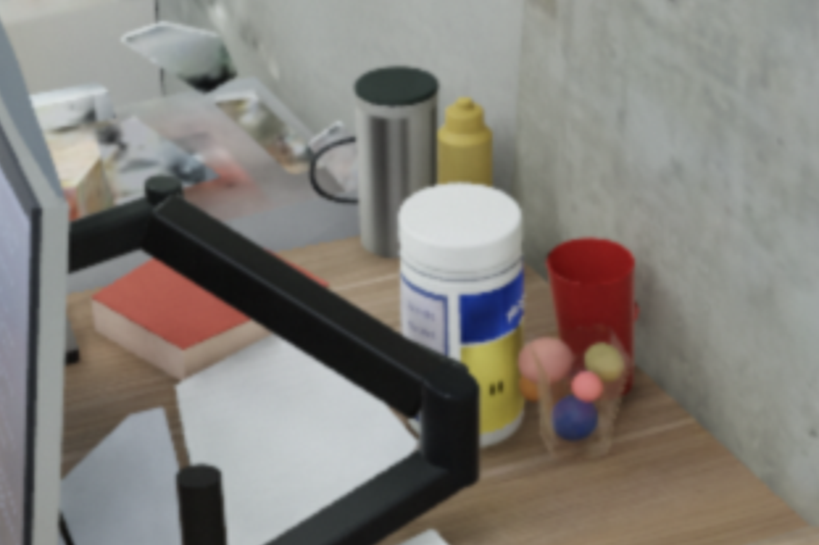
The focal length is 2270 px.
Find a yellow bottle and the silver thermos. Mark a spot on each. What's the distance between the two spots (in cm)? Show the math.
Yellow bottle: pixel (454, 164), depth: about 228.2 cm
Silver thermos: pixel (393, 98), depth: about 231.0 cm
Gap in the image plane: about 8.9 cm
Depth gap = 231.0 - 228.2 = 2.8 cm
Straight-line distance = sqrt(gap in the image plane^2 + depth gap^2) = sqrt(8.9^2 + 2.8^2) = 9.3 cm
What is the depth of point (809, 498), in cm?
194.0
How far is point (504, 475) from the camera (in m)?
2.032
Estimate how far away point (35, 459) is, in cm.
159.2
